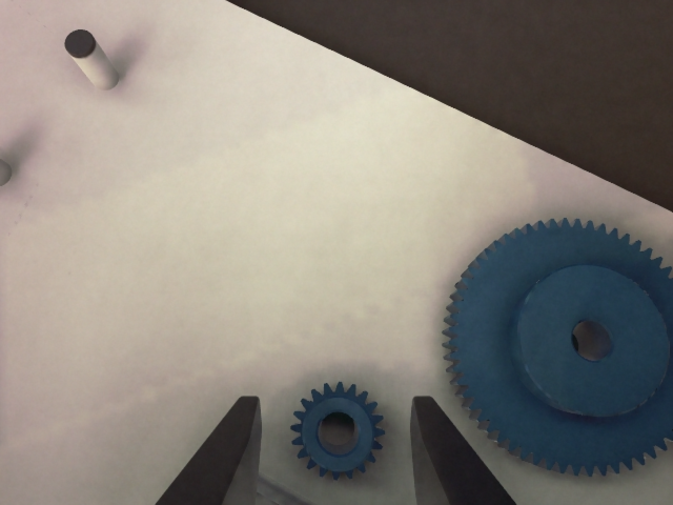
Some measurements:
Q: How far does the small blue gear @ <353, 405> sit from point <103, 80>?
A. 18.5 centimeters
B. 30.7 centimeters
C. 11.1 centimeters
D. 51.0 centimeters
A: C. 11.1 centimeters
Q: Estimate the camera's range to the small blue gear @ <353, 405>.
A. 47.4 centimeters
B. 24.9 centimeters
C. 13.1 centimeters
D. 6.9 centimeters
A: C. 13.1 centimeters
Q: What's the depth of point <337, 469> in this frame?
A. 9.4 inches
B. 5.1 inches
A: B. 5.1 inches
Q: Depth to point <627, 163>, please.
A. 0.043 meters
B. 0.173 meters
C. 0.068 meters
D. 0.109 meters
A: B. 0.173 meters
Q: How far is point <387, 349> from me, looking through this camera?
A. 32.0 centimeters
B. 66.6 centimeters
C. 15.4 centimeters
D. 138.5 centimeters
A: C. 15.4 centimeters
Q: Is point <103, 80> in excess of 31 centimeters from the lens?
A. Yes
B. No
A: B. No
